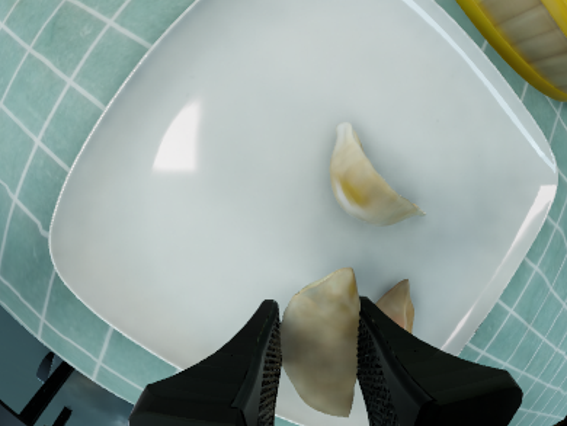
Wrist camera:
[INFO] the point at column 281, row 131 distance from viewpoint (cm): 13.5
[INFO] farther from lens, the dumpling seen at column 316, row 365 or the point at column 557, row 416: point at column 557, row 416
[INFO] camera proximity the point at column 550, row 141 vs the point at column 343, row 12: point at column 343, row 12
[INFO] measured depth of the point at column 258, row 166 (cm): 13.7
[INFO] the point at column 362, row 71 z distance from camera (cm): 13.4
